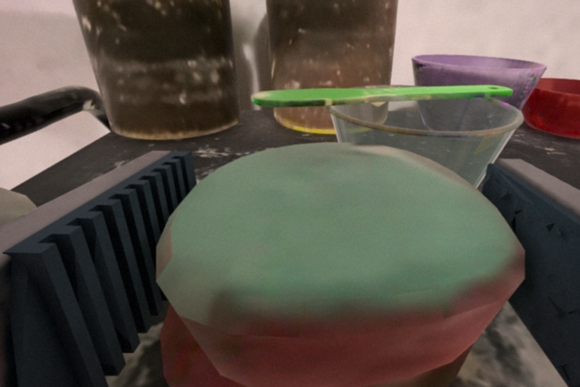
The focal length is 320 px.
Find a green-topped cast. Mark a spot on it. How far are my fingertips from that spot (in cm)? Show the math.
Where the fingertips would meet: at (337, 204), depth ≈ 7.6 cm
Green-topped cast: at (380, 282), depth ≈ 4.4 cm
Ahead = object depth − fingertip depth = 4.4 − 7.6 = -3.2 cm
Right of the fingertips ≈ 0.6 cm
Down from the fingertips ≈ 1.0 cm
Straight-line distance = √(ahead² + right² + down²) = √((-3.2)² + 0.6² + 1.0²) = 3.4 cm
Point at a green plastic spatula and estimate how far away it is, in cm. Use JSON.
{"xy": [485, 90], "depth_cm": 18.6}
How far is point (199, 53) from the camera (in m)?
0.261
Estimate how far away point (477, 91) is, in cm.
18.3
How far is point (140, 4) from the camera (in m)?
0.229
